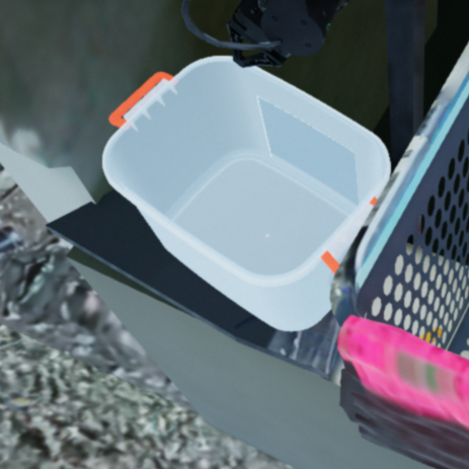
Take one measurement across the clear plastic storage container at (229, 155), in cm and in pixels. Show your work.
Actual span ≈ 25.6 cm
Opposite edges: (187, 267), (295, 87)
Span in pixels = √((295 − 187)² + (267 − 87)²) = 210 px
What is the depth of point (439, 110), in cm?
58.6
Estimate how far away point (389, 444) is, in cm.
69.2
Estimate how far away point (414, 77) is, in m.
1.128
